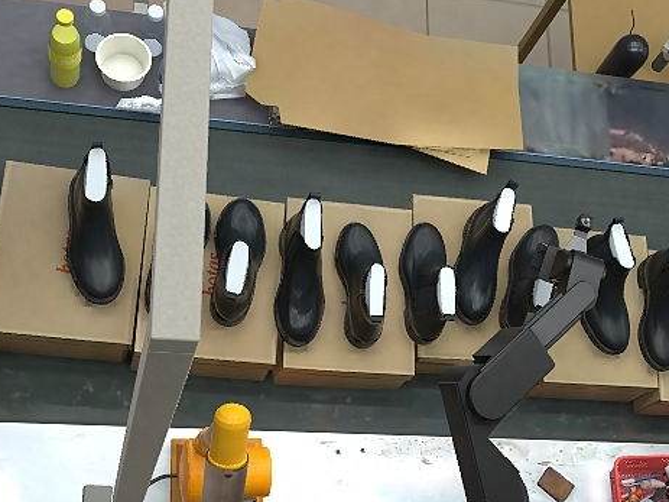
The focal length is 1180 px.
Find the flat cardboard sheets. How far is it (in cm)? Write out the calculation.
Location: (327, 86)
Edge pixels: (251, 52), (519, 115)
Size in the image = √((519 - 251)² + (115 - 52)²) = 275 px
True size ≈ 58.9 cm
Depth = focal length × true size / size in the image = 1180 × 58.9 / 275 = 252.7 cm
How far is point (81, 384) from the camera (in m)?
2.21
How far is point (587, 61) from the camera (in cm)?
301.9
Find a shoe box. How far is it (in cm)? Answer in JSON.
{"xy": [61, 316], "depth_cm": 210.9}
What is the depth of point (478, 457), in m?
1.90
